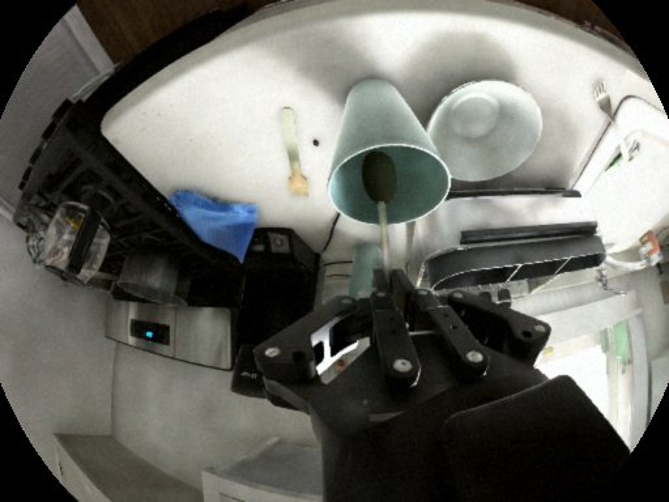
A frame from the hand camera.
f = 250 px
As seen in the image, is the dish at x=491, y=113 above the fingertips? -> yes
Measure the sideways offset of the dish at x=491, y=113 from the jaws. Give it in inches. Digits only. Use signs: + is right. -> +5.6
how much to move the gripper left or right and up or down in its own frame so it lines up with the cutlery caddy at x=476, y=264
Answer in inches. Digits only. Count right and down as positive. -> (+4.5, +0.5)
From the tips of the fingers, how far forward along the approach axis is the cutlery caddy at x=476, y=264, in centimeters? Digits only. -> 6.9
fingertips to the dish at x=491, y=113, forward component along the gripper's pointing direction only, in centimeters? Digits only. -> 9.6
